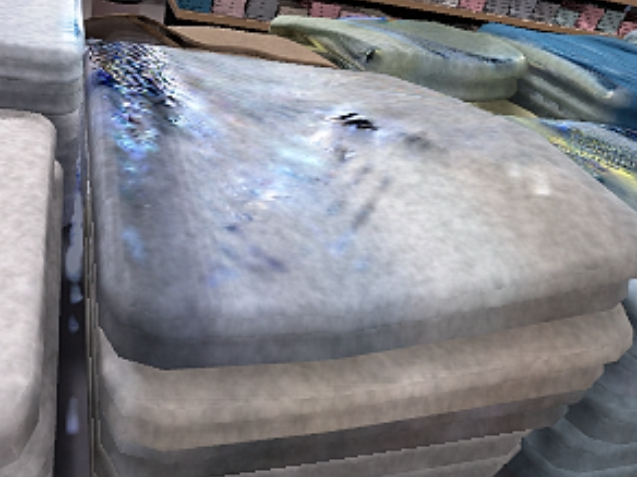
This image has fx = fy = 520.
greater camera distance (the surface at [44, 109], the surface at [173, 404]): The surface at [44, 109]
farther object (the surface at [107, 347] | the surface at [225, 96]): The surface at [225, 96]
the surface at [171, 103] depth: 18.6 cm
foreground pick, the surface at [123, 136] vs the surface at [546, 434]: The surface at [123, 136]
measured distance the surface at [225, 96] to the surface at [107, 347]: 11.9 cm
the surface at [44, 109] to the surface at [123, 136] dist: 11.2 cm
